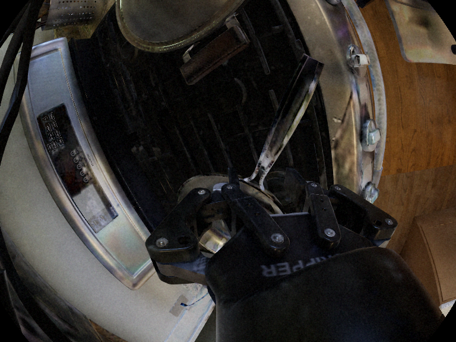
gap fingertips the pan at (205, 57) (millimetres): 131
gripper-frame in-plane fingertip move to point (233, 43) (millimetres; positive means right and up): (-25, 126)
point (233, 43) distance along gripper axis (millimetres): 22
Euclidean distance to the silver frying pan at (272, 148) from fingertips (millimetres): 56
